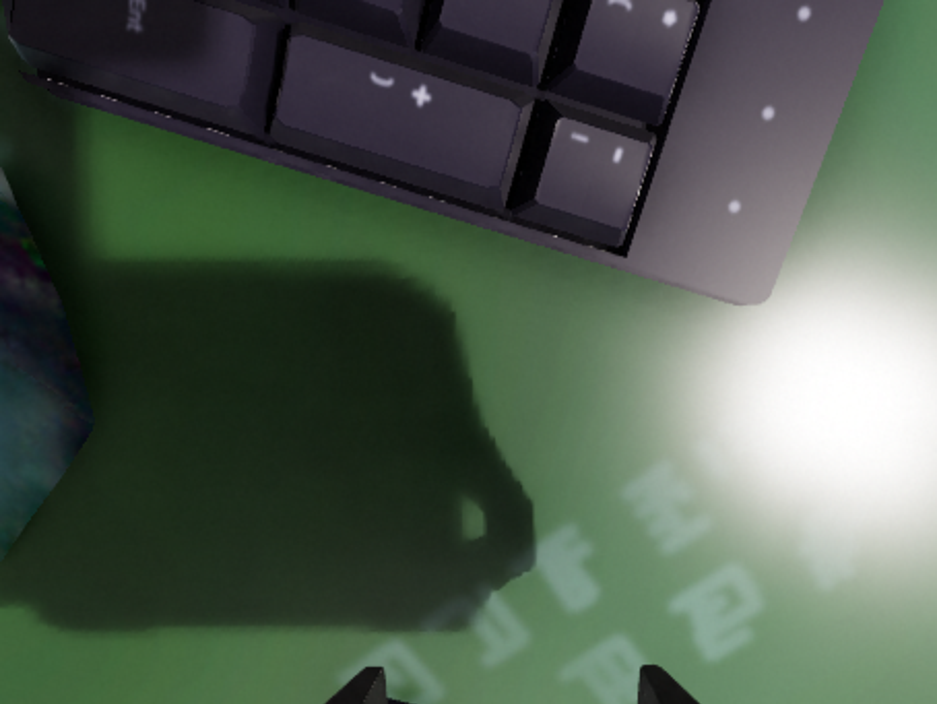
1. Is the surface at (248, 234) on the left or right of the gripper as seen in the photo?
left
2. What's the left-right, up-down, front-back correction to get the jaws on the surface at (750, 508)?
0.048m right / 0.013m up / 0.038m forward
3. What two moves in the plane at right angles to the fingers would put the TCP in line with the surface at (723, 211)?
0.033m right / 0.072m up
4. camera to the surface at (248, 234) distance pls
0.127m
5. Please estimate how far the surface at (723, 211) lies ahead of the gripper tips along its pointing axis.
0.023m
